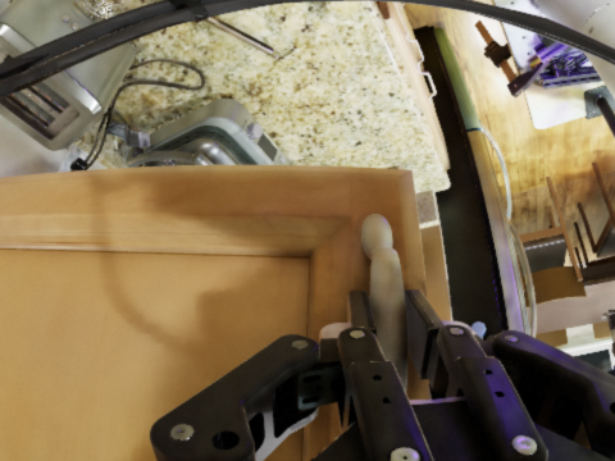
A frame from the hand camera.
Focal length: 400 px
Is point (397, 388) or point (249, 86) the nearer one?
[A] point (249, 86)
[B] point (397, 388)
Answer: B
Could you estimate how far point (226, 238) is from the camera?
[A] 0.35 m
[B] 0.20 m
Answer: B
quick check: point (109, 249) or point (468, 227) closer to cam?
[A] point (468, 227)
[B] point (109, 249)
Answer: B
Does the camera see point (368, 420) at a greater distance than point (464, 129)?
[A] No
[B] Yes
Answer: A
